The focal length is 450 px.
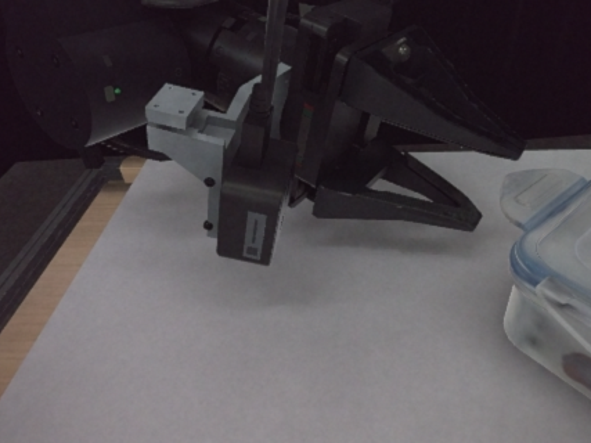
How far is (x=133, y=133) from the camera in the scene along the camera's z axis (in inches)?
58.08

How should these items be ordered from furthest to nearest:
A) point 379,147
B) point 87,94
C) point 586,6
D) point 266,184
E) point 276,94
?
1. point 586,6
2. point 379,147
3. point 276,94
4. point 87,94
5. point 266,184

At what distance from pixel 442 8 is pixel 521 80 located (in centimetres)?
33.6

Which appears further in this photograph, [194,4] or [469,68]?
[469,68]

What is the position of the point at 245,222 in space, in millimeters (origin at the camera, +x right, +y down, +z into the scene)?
(-19, 0, 171)

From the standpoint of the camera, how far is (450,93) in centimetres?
21.1

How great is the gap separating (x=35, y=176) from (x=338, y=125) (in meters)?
1.552

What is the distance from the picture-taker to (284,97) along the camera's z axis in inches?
8.43

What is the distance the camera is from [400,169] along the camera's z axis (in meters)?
0.252

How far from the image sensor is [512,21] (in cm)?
117.3

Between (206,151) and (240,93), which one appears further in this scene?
(240,93)

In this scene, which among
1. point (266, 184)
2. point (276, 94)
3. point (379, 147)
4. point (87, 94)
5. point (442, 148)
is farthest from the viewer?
point (442, 148)

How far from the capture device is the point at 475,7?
1.191m

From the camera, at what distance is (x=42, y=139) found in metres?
1.488

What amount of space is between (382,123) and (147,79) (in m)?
1.271

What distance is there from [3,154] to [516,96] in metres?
1.610

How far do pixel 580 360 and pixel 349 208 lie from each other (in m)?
0.117

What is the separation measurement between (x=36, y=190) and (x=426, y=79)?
4.892 ft

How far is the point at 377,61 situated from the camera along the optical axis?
0.637 feet

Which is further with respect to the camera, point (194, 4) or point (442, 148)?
point (442, 148)

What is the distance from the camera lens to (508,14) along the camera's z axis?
1.159 meters

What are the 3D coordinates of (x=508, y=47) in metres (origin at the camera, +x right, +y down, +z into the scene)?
(0.585, -0.477, 1.220)

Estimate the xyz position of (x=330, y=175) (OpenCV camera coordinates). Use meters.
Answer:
(0.018, -0.025, 0.237)
